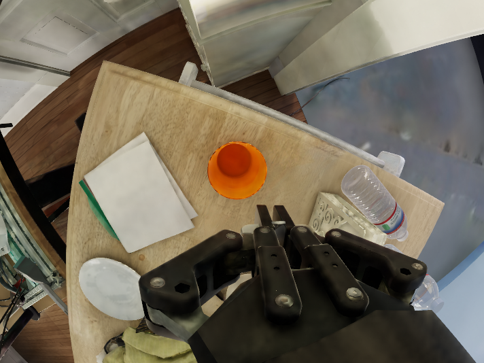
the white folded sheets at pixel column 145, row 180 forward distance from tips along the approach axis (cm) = 22.2
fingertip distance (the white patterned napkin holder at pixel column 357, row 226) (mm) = 176
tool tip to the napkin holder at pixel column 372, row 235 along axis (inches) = 2.5
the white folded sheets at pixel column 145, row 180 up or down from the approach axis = down
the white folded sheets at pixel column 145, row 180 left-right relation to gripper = left
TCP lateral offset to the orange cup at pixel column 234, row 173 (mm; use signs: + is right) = -14
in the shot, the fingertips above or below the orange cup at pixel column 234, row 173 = below
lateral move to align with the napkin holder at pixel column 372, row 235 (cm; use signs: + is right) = 14.5
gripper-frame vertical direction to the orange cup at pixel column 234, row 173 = down
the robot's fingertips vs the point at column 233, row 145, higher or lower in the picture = lower
